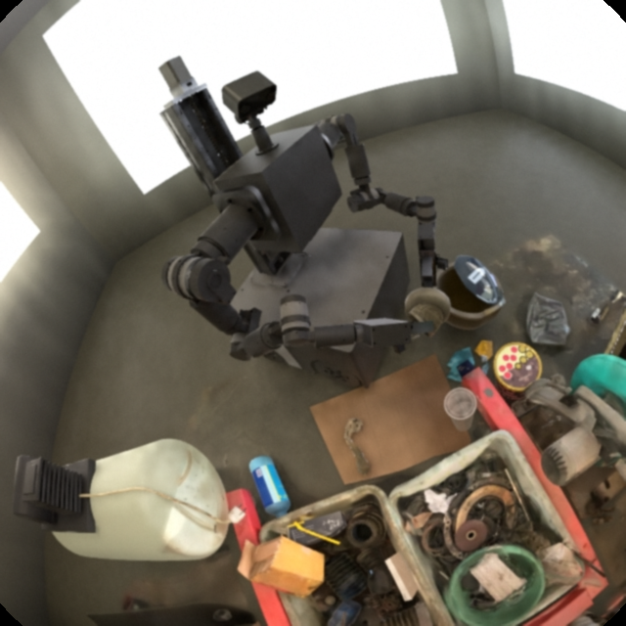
Q1. Depth estimate for the yellow cardboard box at pixel 299,566, please.
A1. 57.4 centimeters.

Q2. How much further from the lens than the point at 196,153 is the gnarled grey-brown strip at pixel 356,450?
A2. 19.3 centimeters.

Q3. Of the grey plastic bag at pixel 550,316 and the clear plastic container at pixel 462,413, which has the smaller depth?
A3. The clear plastic container.

Q4. Who's farther from the camera here, the grey green plastic bin at pixel 535,499 or the point at 393,479?
A4. The point at 393,479.

Q5. How far away from the viewer does the point at 272,468 sit?
A5. 93.8 centimeters.

Q6. I want to know how far the grey green plastic bin at pixel 535,499 is from the clear plastic container at pixel 462,413.
A6. 34.9 centimeters.

Q7. State how much farther from the camera the point at 281,271 is than the point at 380,294.
A7. 19.5 centimeters.

